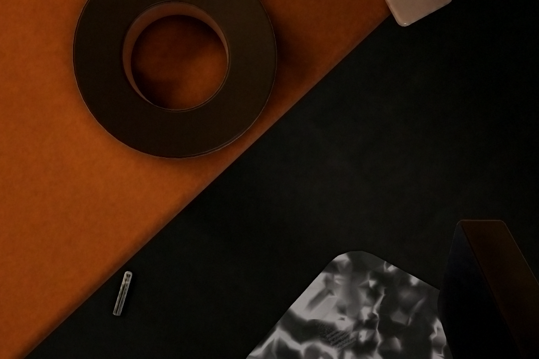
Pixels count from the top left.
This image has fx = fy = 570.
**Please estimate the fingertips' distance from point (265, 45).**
91 millimetres

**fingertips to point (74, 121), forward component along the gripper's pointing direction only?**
91 millimetres

